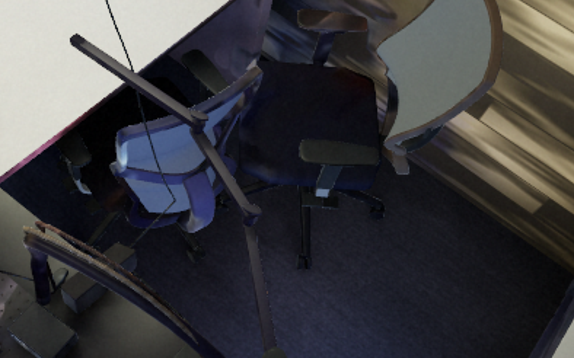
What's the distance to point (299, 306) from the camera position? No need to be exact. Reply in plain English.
I'd say 2.5 metres.
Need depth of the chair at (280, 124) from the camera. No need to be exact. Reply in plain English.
Depth: 2.3 metres.
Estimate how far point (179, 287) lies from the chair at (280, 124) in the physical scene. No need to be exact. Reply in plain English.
0.7 metres or so.
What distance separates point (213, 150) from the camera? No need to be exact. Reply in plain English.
1.2 metres, roughly.
